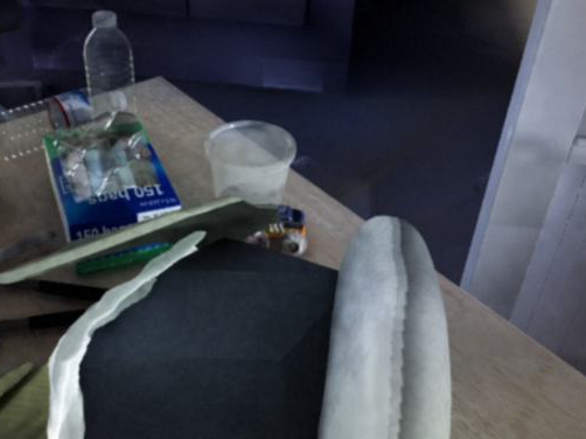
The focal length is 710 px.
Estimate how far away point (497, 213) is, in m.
1.226
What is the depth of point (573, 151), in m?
1.135
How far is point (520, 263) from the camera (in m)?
1.293
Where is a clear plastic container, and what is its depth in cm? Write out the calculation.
Location: (237, 157)
Endpoints: (205, 154), (289, 167)
Span in the image = sqrt((289 - 205)^2 + (167 - 154)^2) = 85 px
Actual span ≈ 10.4 cm
Distance from the camera = focal length * actual span / span in the image = 710 * 10.4 / 85 = 86.9 cm
